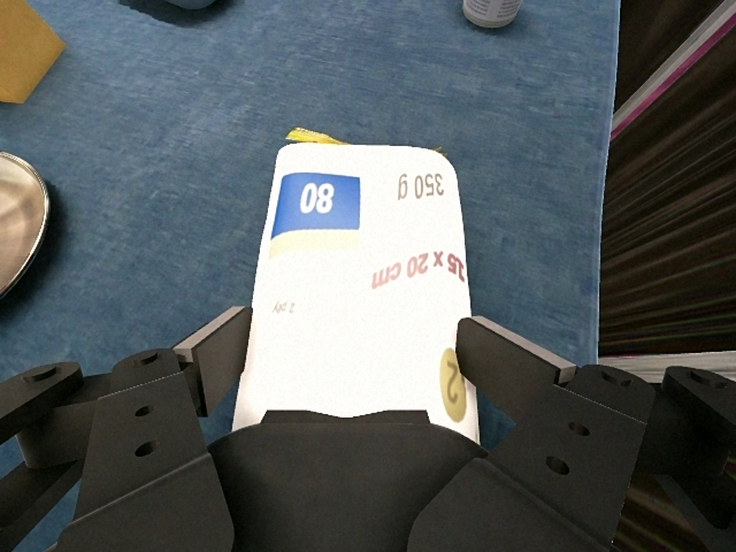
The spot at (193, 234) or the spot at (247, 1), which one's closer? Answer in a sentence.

Looking at the spot at (247, 1) and the spot at (193, 234), the camera sits closer to the spot at (193, 234).

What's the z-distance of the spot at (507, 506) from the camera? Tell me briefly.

The scene depth at the spot at (507, 506) is 26 mm.

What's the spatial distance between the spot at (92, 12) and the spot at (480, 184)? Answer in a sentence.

The distance of the spot at (92, 12) from the spot at (480, 184) is about 378 mm.

